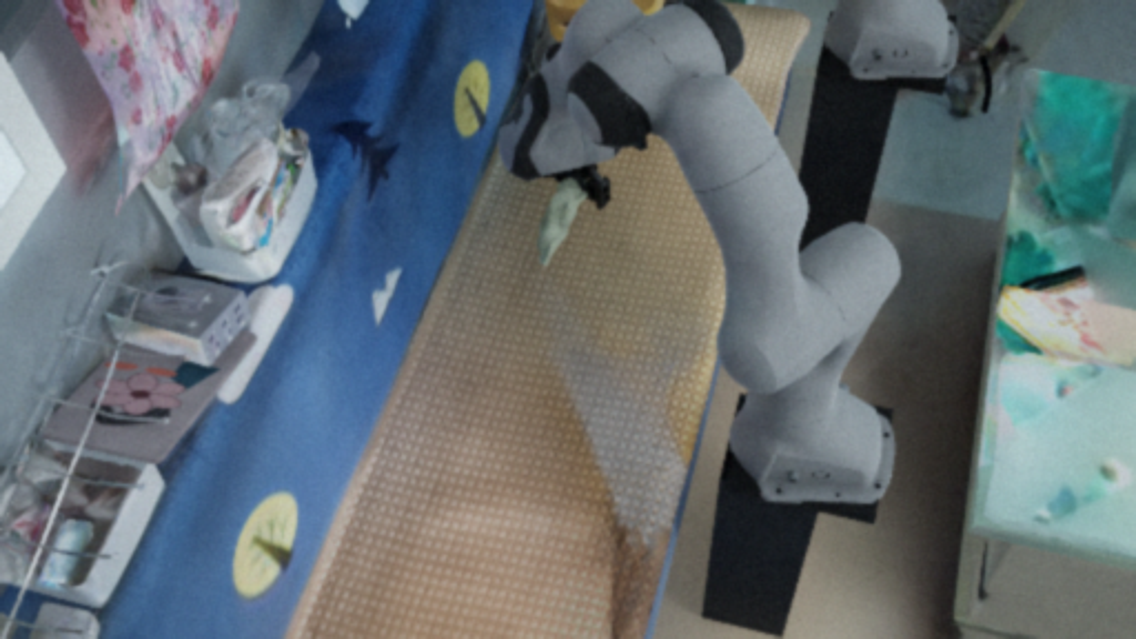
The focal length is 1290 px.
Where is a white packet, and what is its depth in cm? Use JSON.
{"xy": [222, 220], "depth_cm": 149.2}
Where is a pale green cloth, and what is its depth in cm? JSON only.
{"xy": [555, 234], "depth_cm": 208.2}
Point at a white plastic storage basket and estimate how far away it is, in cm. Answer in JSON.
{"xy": [305, 178], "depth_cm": 169.1}
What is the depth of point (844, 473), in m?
1.703
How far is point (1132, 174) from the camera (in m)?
2.037
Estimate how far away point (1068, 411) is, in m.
1.890
